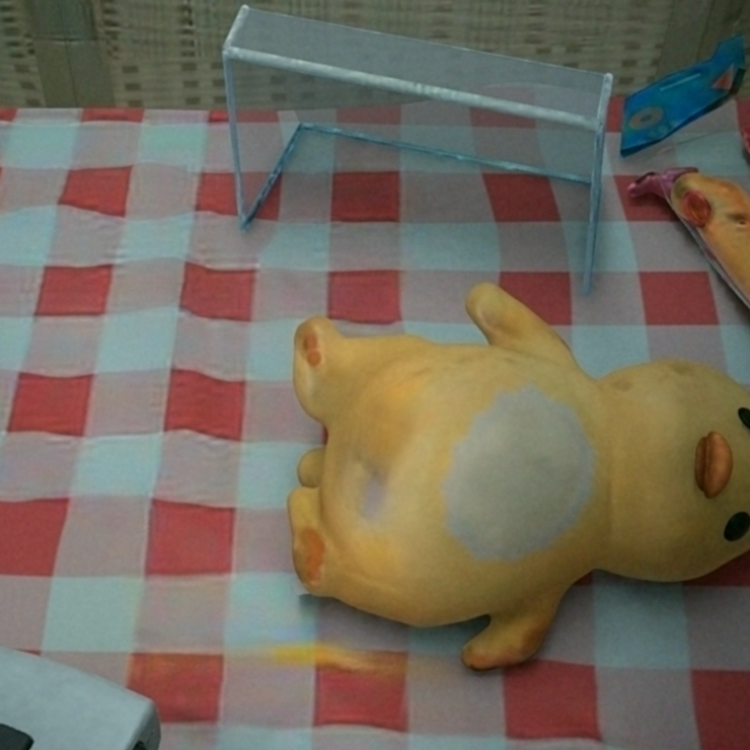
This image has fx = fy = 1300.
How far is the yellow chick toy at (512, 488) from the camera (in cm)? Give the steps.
Physical size ≈ 18.9 cm
Edges: (303, 408), (718, 567)
Size in the image = √((718 - 303)² + (567 - 408)²) = 444 px
Depth = focal length × physical size / size in the image = 1300 × 18.9 / 444 = 55.3 cm
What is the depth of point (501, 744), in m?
0.54
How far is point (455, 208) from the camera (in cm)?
76.1
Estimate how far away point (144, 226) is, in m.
0.76
